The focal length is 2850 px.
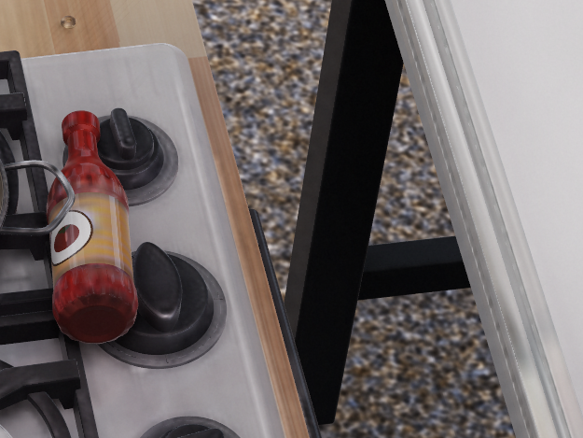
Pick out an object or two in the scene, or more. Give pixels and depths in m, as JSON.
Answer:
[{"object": "red bottle", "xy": [98, 301], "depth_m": 1.117}]

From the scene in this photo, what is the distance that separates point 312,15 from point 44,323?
0.889 meters

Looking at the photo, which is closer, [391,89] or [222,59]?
[391,89]

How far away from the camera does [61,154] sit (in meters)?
1.215

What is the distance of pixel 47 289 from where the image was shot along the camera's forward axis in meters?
1.156

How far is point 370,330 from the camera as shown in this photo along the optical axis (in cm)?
184.6

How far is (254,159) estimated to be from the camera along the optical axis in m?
1.924

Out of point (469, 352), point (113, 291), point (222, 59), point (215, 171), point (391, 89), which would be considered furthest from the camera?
point (222, 59)

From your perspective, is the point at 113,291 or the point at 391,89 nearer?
the point at 113,291

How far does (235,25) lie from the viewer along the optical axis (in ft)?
6.550

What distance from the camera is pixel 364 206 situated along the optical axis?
1.621 metres

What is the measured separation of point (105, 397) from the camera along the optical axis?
3.743ft

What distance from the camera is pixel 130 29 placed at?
127.8 cm

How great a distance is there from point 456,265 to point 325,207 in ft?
0.402

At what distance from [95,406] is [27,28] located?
213 millimetres

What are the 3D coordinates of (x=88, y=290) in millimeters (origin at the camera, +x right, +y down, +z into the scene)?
(-80, 28, 1117)

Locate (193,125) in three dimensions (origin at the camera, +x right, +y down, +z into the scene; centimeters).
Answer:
(-4.2, -4.0, 123.2)

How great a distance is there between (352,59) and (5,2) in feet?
0.928
